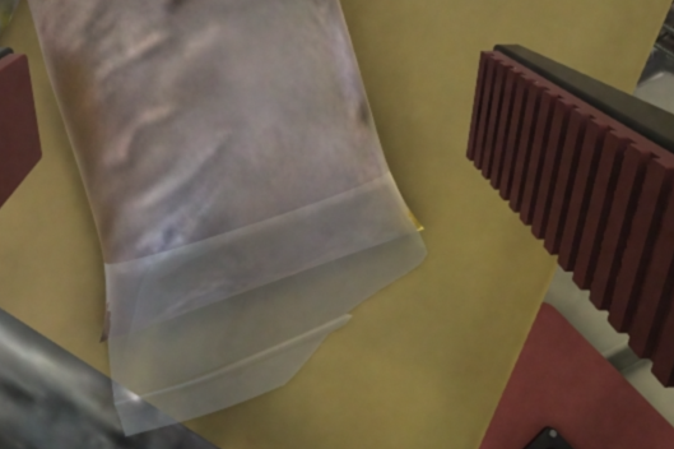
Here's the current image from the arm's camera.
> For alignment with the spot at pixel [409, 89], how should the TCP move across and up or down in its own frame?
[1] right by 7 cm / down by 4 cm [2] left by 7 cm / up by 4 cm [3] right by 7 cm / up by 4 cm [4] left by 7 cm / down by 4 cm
[1]
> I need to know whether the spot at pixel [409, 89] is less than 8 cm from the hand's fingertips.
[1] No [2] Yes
[1]
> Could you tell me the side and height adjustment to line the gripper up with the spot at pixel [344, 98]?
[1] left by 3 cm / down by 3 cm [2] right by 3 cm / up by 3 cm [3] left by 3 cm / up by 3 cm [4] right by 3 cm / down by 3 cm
[4]
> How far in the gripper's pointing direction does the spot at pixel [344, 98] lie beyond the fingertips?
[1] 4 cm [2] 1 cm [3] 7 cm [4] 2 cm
[3]
